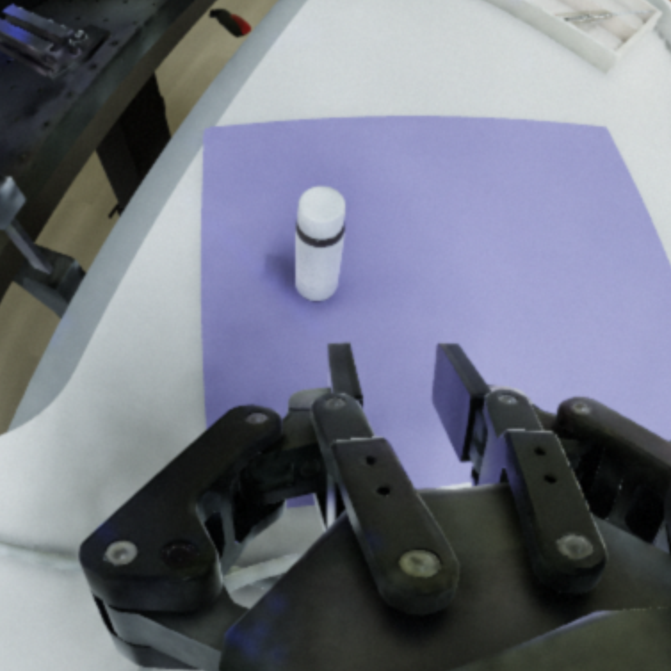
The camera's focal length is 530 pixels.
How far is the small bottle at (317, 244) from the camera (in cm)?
25.4
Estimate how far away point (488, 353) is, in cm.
29.4
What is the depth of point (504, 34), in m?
0.41
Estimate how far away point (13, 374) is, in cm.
102.0
